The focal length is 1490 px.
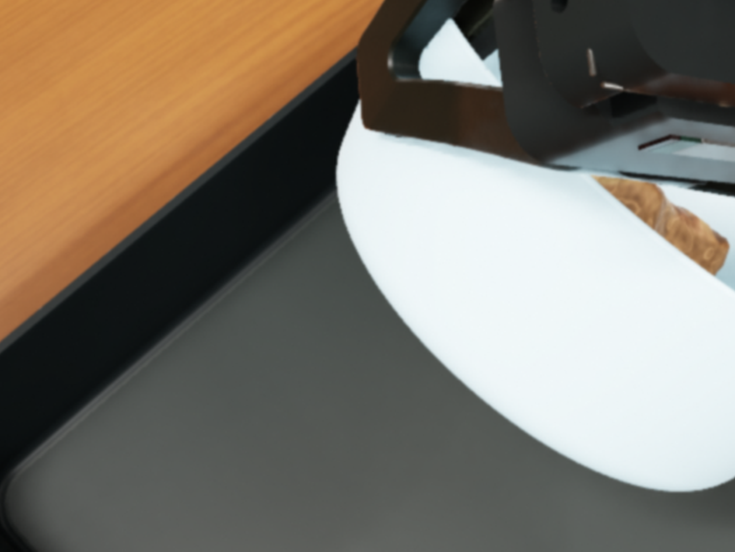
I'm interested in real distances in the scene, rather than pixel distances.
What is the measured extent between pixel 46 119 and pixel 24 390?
88mm

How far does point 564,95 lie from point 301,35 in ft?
0.871

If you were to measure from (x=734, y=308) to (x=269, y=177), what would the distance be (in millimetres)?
166

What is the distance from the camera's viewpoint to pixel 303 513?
0.362 metres

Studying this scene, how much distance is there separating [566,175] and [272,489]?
0.164 m

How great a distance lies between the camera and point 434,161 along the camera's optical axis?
0.242 meters

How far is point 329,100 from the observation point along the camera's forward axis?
1.194ft

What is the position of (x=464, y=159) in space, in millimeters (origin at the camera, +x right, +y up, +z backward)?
(15, 19, -237)

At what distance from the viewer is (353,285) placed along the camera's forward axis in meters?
0.383

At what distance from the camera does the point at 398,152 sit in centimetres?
25.0

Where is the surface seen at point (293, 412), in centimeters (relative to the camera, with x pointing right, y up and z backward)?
(-1.8, -3.4, -37.1)

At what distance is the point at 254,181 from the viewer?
14.30 inches

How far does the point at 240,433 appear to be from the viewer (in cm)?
36.9

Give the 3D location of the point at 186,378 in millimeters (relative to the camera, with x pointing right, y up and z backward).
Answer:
(-45, -25, -375)

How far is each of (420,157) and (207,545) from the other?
0.149 meters

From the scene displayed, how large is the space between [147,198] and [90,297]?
5.7 centimetres

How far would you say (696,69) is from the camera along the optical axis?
0.150 m

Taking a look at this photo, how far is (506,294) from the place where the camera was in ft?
0.781
